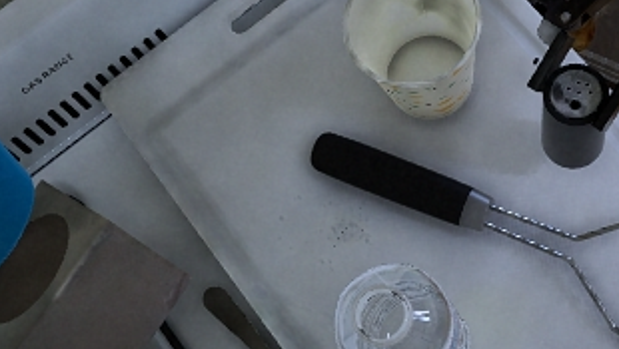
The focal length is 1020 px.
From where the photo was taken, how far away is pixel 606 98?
0.558 m

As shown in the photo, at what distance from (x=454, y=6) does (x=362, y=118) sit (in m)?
0.111

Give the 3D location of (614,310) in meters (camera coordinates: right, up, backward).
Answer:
(0.200, -0.090, -0.658)

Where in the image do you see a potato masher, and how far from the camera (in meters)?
[472, 206], 0.666 meters

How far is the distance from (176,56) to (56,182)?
5.49 inches

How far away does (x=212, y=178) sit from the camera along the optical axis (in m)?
0.742

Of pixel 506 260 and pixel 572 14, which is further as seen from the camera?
pixel 506 260

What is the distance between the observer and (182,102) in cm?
76.4

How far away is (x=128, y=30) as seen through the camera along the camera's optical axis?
766 mm

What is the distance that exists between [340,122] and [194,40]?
131 mm

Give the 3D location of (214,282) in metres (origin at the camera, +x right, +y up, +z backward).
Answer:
(-0.068, -0.078, -0.768)

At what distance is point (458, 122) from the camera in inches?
28.01

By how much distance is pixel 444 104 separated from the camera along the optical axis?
0.680 meters

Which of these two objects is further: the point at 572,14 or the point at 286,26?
the point at 286,26

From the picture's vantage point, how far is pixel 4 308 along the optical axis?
2.451 feet

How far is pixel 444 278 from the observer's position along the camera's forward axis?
0.688 metres

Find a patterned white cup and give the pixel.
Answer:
(412, 10)

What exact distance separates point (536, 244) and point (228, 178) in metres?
0.225
